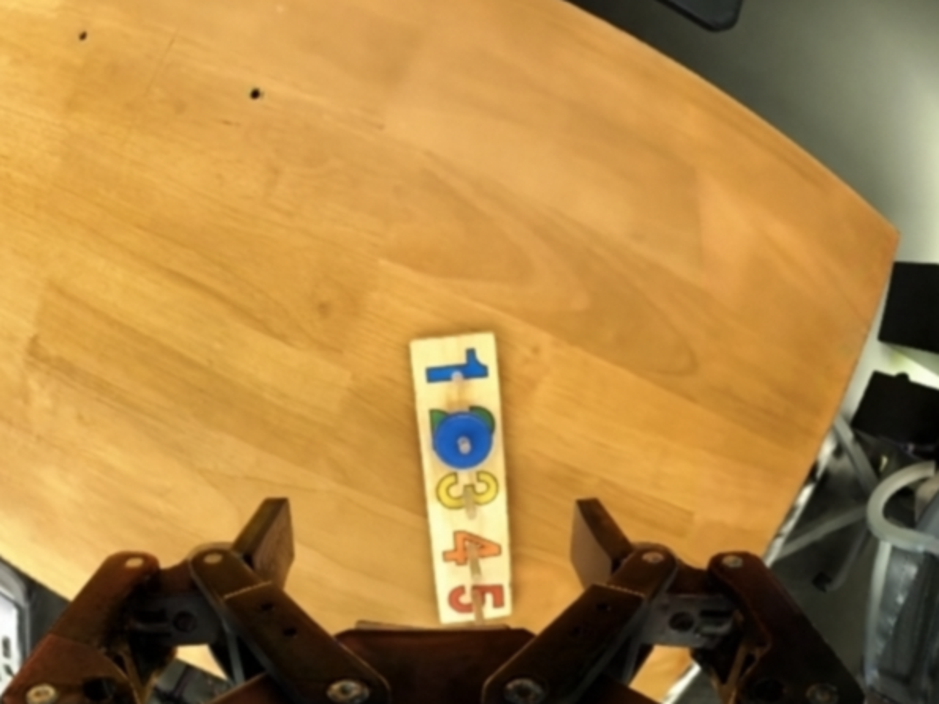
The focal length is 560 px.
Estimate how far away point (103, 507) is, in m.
0.371
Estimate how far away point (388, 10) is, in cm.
32.9
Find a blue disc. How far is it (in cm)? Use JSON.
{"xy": [448, 435], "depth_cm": 34.8}
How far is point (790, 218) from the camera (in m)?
0.358
